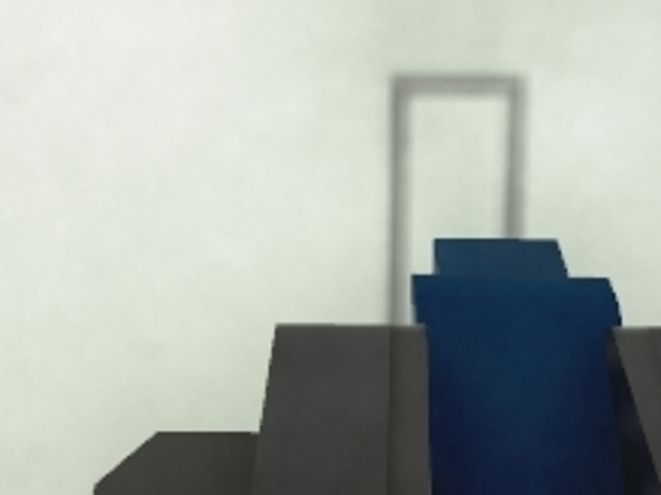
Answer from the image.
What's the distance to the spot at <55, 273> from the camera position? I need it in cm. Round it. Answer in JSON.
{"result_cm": 13}
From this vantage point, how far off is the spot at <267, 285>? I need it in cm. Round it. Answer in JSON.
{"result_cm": 13}
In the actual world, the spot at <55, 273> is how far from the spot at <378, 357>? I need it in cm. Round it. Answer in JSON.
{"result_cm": 5}
